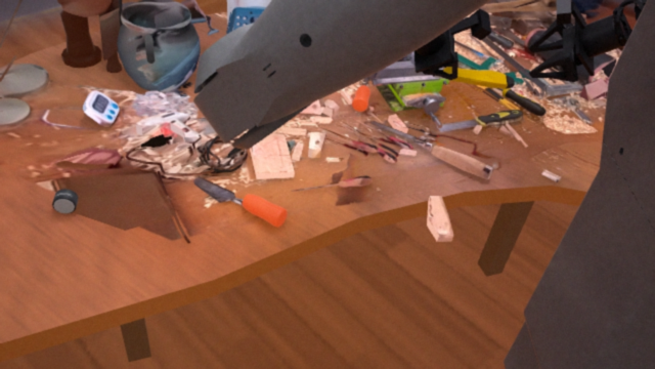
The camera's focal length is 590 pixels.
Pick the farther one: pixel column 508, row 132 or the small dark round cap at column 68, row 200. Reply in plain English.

I'd go with pixel column 508, row 132.

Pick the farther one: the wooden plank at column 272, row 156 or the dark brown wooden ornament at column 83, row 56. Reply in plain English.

I'd go with the dark brown wooden ornament.

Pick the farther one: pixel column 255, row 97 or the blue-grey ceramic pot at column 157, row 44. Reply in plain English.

I'd go with the blue-grey ceramic pot at column 157, row 44.

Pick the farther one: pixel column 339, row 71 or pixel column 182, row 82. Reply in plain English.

I'd go with pixel column 182, row 82.

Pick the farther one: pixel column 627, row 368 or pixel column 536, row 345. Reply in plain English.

I'd go with pixel column 536, row 345.

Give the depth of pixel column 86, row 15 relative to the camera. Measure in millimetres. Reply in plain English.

Its depth is about 1173 mm.

